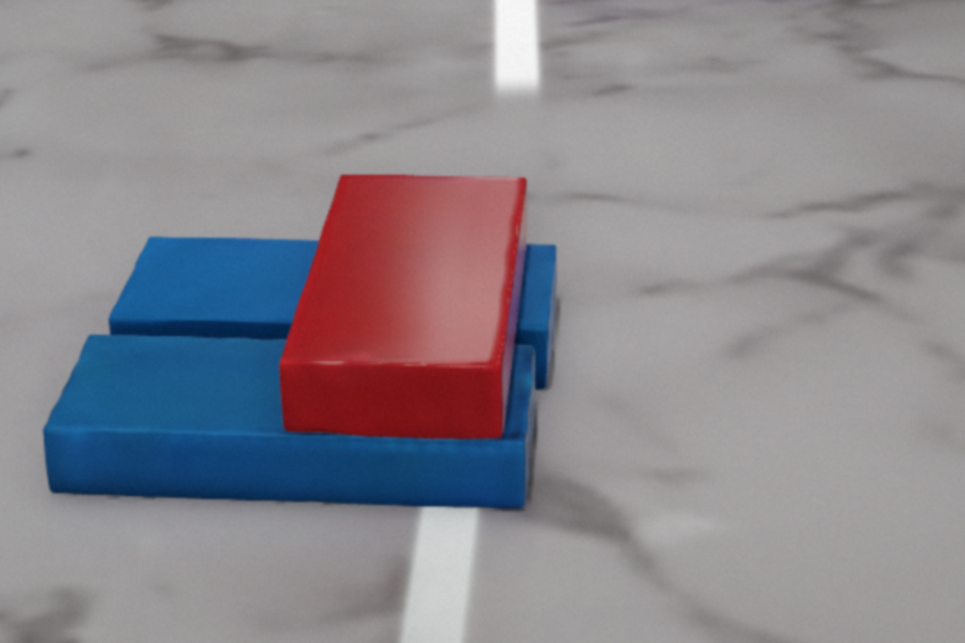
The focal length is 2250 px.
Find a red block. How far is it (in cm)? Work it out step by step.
Position in the image: (382, 355)
Endpoints: (300, 297), (517, 311)
Apparent size = sqrt((517 - 300)^2 + (311 - 297)^2) = 217 px
Actual size ≈ 2.0 cm
Distance = focal length * actual size / apparent size = 2250 * 2.0 / 217 = 20.7 cm
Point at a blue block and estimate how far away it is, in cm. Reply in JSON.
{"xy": [163, 441], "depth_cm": 20.0}
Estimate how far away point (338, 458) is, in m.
0.198
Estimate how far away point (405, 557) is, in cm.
19.2
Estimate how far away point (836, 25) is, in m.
0.312
